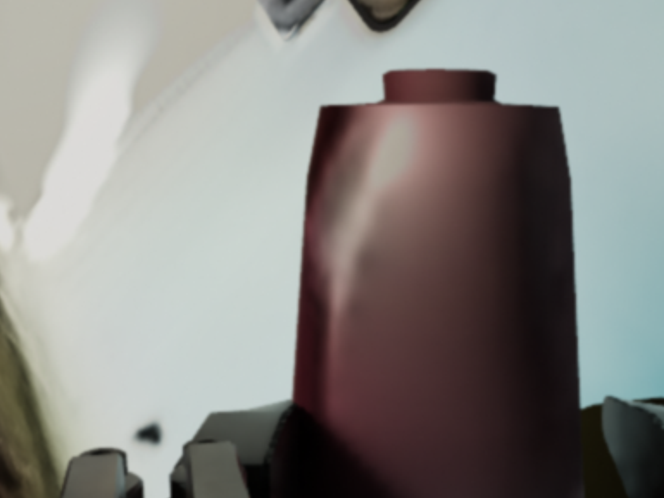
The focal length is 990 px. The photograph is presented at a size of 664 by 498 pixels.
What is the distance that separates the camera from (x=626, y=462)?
0.562ft

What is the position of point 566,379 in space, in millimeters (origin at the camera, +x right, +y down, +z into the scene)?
(41, 23, 169)

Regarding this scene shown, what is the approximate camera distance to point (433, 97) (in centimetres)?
16.8

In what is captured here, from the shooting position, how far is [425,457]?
159 millimetres

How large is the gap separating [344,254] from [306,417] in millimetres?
31

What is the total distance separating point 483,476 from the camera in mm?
159

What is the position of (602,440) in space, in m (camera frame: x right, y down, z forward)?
(0.069, 0.049, 0.248)

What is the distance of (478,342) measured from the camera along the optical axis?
0.158 metres

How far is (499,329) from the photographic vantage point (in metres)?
0.159

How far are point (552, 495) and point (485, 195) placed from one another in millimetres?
53

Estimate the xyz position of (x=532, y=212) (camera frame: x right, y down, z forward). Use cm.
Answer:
(3.3, -0.6, 16.0)

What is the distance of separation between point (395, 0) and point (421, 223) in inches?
8.18

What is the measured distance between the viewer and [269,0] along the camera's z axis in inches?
15.26

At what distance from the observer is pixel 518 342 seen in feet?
0.525

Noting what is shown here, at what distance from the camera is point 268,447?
14.3cm

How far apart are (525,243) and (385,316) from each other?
26 millimetres

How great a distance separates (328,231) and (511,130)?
34 mm

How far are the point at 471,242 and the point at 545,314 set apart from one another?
19mm
